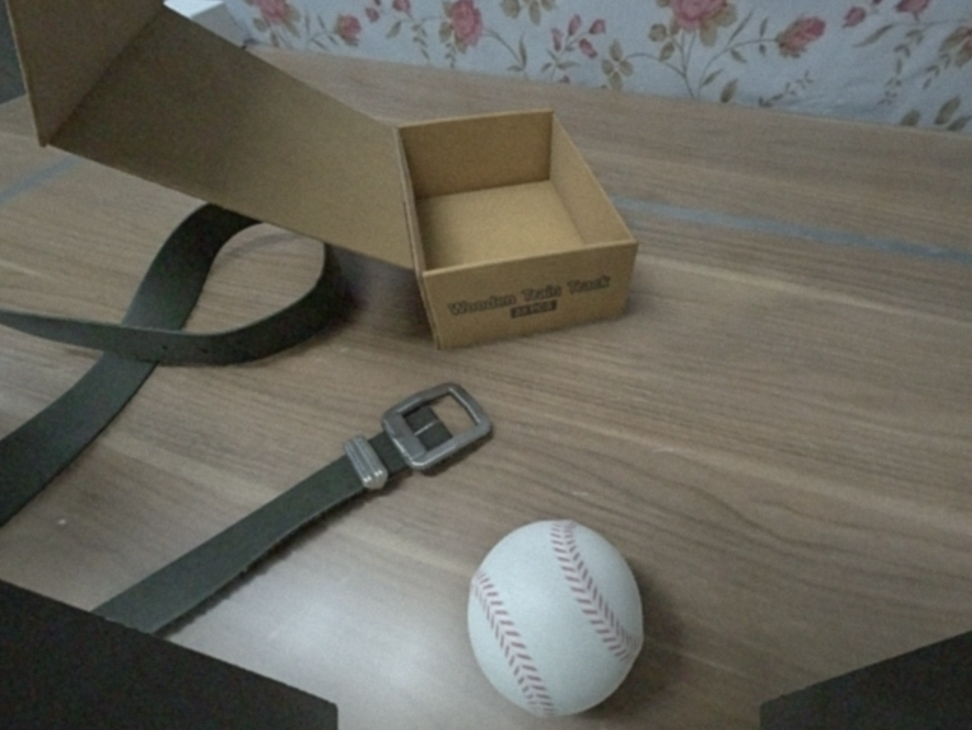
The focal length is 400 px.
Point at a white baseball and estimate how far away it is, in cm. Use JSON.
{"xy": [568, 629], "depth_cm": 13.4}
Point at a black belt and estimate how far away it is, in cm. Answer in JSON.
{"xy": [159, 308], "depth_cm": 30.0}
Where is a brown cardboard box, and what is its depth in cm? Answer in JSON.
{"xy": [223, 114], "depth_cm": 22.2}
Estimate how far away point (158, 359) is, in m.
0.278
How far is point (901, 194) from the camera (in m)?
0.398
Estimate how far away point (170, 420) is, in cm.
26.1
